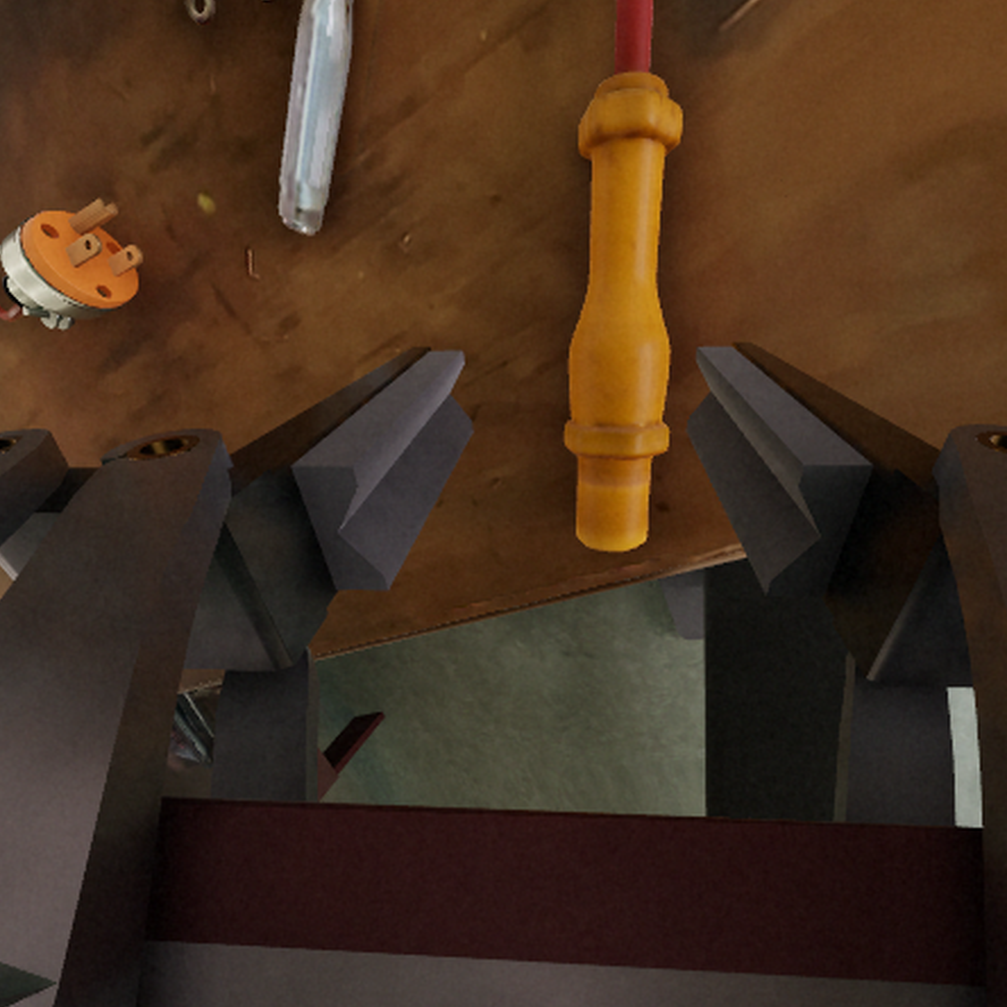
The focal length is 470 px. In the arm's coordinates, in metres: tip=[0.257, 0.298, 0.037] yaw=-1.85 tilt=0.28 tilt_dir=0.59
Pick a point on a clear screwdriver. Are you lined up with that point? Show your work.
Clear screwdriver: at (300, 159)
Spot straight below the gripper: (593, 379)
Error right in the image ≈ -0.095 m
Error up in the image ≈ 0.061 m
Image right, in the arm's axes = (cos(yaw), sin(yaw)) = (cos(-1.85), sin(-1.85)) = (-0.276, -0.961)
Image up, in the arm's axes = (-sin(yaw), cos(yaw)) = (0.961, -0.276)
Move = error right × image right + error up × image up = -0.095 × (-0.276, -0.961) + 0.061 × (0.961, -0.276) = (0.085, 0.074) m
Goal = tip + move = (0.257, 0.298) + (0.085, 0.074) = (0.342, 0.372) m
Length of the move = √(0.085² + 0.074²) = 0.113 m
Lined up (within 0.02 m)? 0.113 ≥ 0.02, so no
